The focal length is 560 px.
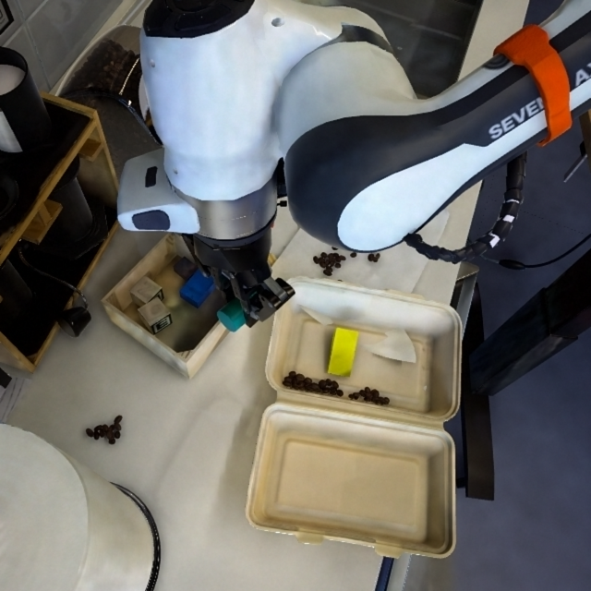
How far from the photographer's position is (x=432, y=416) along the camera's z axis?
0.666 metres

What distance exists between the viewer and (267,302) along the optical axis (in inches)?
20.52

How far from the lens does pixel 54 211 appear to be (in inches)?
23.74

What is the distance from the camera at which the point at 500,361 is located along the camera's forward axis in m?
1.342

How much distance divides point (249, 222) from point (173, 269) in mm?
342

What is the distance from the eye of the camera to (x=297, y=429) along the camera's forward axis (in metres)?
0.664

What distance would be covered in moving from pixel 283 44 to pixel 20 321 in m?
0.491

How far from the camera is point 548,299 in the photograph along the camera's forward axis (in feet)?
3.794

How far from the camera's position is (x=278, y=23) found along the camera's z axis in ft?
1.105

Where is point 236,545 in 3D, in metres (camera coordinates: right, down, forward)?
(-0.065, 0.277, 0.619)

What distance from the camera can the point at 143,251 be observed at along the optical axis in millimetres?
768

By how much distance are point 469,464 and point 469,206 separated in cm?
82.0

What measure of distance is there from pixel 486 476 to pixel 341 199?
1299 mm

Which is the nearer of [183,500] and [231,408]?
[183,500]

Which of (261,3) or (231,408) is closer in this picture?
(261,3)

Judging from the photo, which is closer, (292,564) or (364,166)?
(364,166)

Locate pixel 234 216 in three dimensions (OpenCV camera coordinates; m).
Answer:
(-0.047, -0.061, 0.429)
